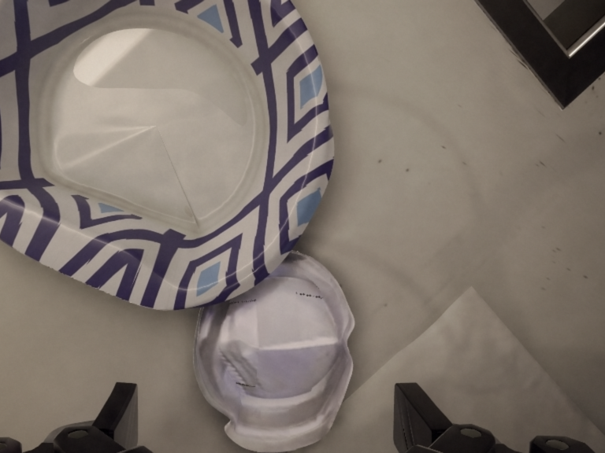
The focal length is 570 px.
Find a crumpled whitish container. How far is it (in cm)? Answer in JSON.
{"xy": [316, 362], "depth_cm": 25.1}
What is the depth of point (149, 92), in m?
0.249
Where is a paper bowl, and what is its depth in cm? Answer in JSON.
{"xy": [16, 83], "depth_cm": 23.0}
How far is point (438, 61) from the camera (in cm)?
25.6
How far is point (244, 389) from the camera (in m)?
0.263
